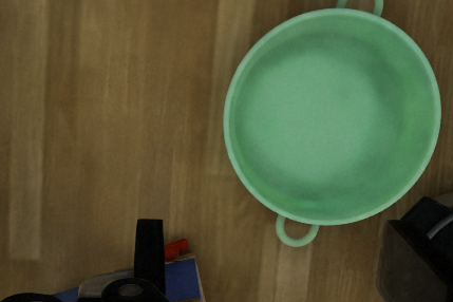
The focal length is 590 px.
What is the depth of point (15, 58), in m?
0.477
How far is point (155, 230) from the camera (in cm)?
15.3
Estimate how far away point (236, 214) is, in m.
0.494
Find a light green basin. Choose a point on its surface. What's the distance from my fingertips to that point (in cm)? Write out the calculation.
Where the fingertips would meet: pixel (266, 245), depth ≈ 17.0 cm
Light green basin: pixel (328, 140), depth ≈ 47.8 cm
Ahead = object depth - fingertip depth = 47.8 - 17.0 = 30.8 cm
Right of the fingertips ≈ 11.0 cm
Down from the fingertips ≈ -5.6 cm
Total distance = sqrt(ahead^2 + right^2 + down^2) = sqrt(30.8^2 + 11.0^2 + (-5.6)^2) = 33.2 cm
